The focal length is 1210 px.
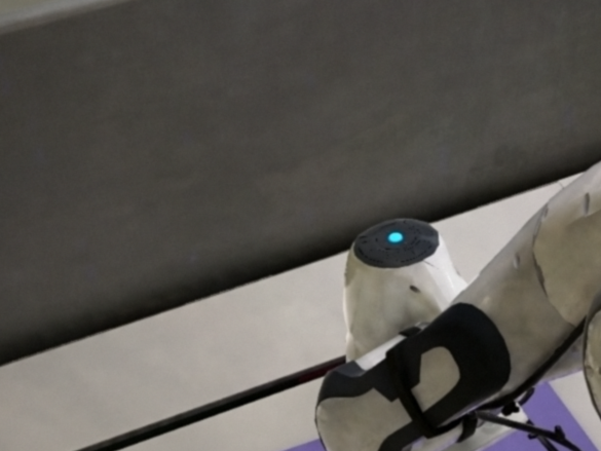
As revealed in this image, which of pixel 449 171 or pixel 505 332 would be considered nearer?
pixel 505 332

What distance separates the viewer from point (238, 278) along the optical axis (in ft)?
4.860

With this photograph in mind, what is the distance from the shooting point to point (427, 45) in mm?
1367

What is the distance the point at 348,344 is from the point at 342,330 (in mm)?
342

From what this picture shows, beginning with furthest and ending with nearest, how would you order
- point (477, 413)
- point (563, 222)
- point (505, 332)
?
point (477, 413)
point (505, 332)
point (563, 222)

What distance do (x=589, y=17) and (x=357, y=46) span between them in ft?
1.003

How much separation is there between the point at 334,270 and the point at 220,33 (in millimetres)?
347

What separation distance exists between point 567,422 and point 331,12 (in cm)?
50.2

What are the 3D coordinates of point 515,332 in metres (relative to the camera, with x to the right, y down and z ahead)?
(0.133, 0.066, 0.740)

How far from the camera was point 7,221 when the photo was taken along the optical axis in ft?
4.248

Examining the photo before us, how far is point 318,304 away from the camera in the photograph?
1416 mm

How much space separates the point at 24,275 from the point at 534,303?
30.31 inches

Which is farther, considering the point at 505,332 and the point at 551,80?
the point at 551,80

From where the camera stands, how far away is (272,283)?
1.448 metres

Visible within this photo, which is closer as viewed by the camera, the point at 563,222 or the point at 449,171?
the point at 563,222

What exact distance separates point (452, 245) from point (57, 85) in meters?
0.527

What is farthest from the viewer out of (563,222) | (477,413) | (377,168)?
(377,168)

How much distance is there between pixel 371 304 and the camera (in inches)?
38.14

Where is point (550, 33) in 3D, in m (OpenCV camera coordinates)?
(0.295, -0.227, 1.428)

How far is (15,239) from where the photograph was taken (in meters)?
1.314

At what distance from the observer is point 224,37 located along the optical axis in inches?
49.46

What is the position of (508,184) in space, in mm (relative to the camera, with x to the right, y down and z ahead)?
(270, -54, 1564)

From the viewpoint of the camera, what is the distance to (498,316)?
2.443 ft
